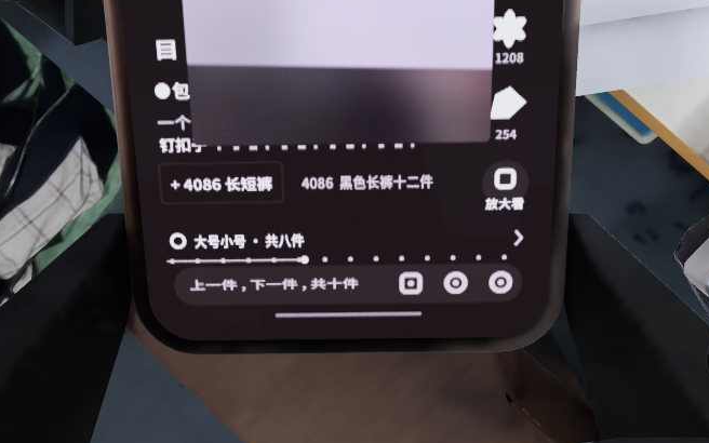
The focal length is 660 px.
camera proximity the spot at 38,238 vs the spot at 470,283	spot at 470,283
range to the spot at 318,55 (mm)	114
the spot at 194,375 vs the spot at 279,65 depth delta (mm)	636
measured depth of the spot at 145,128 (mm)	118
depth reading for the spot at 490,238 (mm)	123
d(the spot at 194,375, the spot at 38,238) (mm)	548
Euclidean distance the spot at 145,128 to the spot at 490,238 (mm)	66
